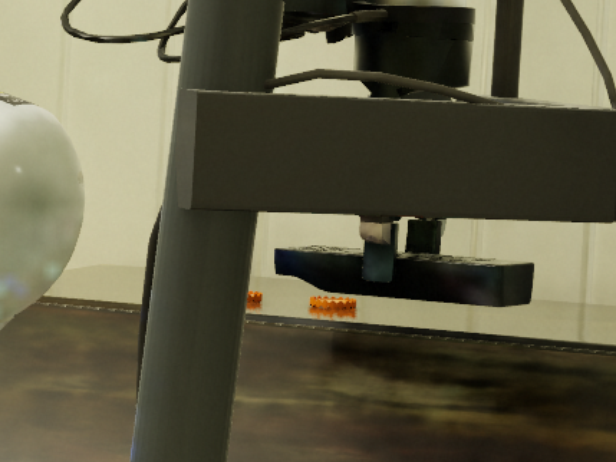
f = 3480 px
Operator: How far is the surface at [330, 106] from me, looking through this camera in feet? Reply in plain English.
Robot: 4 feet or so.
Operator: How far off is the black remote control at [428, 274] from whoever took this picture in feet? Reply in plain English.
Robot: 7 feet from the camera.
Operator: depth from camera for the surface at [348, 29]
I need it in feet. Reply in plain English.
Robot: Approximately 7 feet.
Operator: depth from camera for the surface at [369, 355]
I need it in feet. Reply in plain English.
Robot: About 7 feet from the camera.
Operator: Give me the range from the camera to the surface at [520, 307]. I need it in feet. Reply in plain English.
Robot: Approximately 8 feet.
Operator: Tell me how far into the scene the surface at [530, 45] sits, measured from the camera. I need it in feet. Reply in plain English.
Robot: Roughly 8 feet from the viewpoint.
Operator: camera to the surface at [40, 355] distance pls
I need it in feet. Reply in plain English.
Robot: It's roughly 8 feet from the lens.
